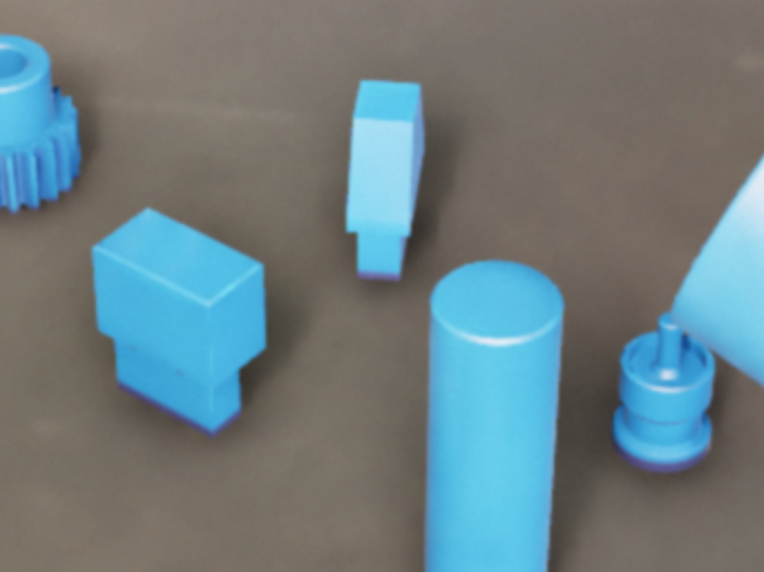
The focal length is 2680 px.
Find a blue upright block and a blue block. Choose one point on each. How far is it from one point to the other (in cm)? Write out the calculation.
Blue upright block: pixel (378, 191), depth ≈ 38.6 cm
Blue block: pixel (191, 287), depth ≈ 35.3 cm
Gap across the image ≈ 2.8 cm
Depth gap = 38.6 − 35.3 = 3.3 cm
Straight-line distance = √(gap across the image² + depth gap²) = √(2.8² + 3.3²) = 4.3 cm
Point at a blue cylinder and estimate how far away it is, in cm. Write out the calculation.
Location: (472, 432)
Edges: (427, 448), (553, 451)
Apparent size = √((553 − 427)² + (451 − 448)²) = 126 px
Physical size ≈ 1.5 cm
Depth = focal length × physical size ÷ apparent size = 2680 × 1.5 ÷ 126 = 31.9 cm
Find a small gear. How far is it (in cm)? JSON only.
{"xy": [5, 97], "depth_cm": 39.8}
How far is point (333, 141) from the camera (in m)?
0.424
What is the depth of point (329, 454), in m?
0.366
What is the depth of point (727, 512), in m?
0.358
